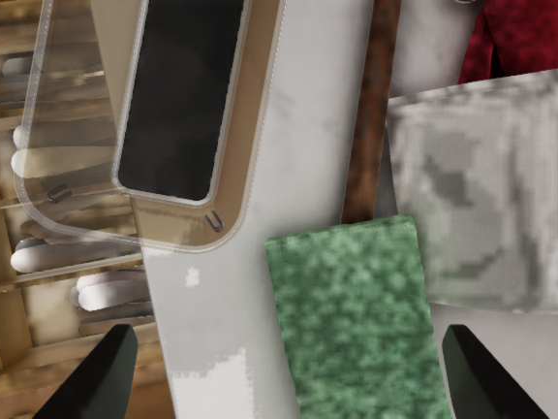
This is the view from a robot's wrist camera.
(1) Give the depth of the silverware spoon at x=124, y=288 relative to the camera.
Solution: The depth is 373 millimeters.
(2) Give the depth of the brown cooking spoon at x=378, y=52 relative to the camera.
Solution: The depth is 203 millimeters.
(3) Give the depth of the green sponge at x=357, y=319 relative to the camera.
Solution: The depth is 195 millimeters.
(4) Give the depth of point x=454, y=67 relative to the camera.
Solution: The depth is 223 millimeters.
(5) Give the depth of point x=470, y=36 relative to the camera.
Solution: The depth is 223 millimeters.
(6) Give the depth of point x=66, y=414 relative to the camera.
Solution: The depth is 91 millimeters.
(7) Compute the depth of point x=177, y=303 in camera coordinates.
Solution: About 211 millimeters from the camera.
